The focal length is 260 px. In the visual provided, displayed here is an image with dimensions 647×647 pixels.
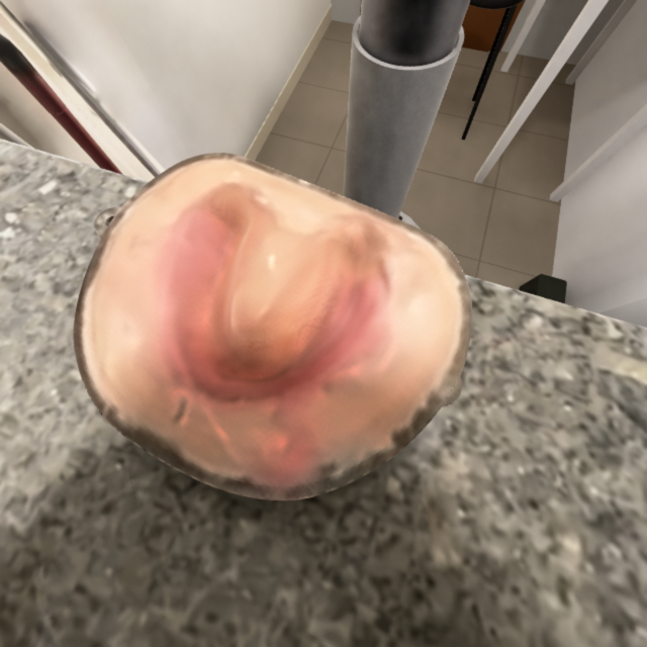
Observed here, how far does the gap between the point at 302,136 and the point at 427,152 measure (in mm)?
706

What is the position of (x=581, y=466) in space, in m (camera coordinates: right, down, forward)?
(0.091, 0.050, 0.091)

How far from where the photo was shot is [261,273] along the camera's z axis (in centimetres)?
7.3

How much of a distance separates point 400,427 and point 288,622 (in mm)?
77

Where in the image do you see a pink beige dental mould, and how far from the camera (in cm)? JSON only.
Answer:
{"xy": [261, 316], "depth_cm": 7.0}

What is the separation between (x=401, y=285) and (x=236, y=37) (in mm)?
1564

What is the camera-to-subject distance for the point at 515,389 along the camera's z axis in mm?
99

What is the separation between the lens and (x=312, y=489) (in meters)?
0.058

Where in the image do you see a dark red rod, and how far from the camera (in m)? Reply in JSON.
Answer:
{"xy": [27, 71], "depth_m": 0.346}

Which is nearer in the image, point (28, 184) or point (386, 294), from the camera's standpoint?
point (386, 294)

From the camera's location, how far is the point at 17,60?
1.099 feet

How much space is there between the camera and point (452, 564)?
8.4cm

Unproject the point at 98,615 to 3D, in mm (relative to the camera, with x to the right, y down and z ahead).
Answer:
(-72, 93, 82)

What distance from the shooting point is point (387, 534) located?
0.086 meters

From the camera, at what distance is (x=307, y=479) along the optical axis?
59 millimetres

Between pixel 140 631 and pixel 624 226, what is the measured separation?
57.56 inches

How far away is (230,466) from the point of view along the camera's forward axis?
0.060 metres

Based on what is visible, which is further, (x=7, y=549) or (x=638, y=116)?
(x=638, y=116)

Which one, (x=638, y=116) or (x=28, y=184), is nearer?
(x=28, y=184)
